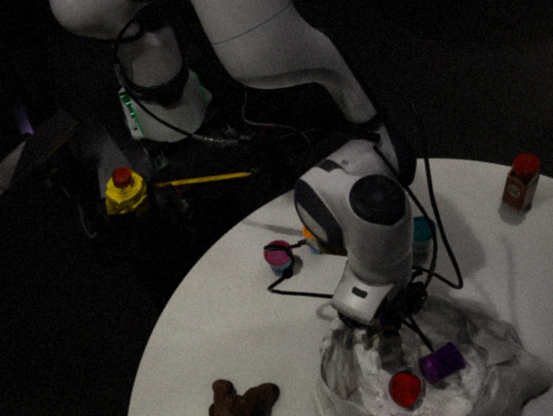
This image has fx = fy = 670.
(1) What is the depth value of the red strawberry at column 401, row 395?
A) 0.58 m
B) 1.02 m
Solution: B
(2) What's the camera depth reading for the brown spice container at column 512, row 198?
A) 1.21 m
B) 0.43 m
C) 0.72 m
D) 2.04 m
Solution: A
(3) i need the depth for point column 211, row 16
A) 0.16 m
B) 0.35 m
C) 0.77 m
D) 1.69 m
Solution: C
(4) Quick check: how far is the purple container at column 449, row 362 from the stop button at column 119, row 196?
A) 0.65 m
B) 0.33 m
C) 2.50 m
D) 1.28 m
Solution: A
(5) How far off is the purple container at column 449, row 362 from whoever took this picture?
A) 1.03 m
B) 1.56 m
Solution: A
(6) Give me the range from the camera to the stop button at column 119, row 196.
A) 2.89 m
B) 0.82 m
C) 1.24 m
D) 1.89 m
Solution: C
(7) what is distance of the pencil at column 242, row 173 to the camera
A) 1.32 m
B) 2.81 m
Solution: A
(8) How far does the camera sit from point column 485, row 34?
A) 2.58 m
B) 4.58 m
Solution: A
